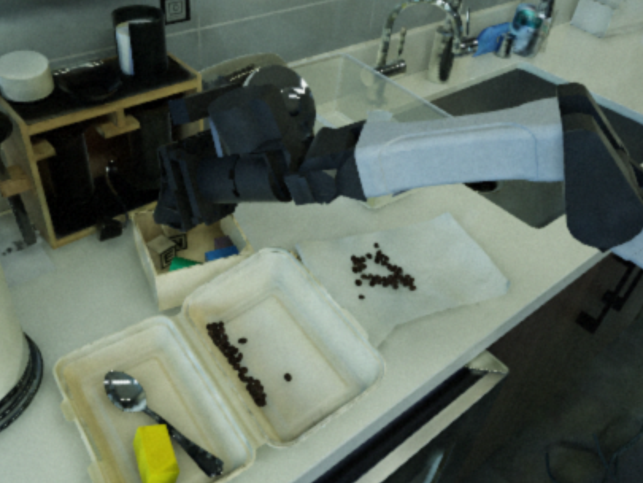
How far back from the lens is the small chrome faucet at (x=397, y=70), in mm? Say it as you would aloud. One thousand one hundred ninety-eight millimetres
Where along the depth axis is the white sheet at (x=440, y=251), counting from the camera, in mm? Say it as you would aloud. Eight hundred ninety-five millimetres
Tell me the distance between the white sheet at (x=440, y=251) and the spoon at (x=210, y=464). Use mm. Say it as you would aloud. Four hundred sixty-six millimetres
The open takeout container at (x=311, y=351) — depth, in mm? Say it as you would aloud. Seven hundred two millimetres
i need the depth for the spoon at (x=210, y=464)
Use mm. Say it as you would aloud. Five hundred ninety-eight millimetres
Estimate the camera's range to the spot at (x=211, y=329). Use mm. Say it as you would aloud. Seven hundred thirty-four millimetres
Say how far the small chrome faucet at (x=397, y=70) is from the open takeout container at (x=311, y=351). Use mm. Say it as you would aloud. Seven hundred eight millimetres
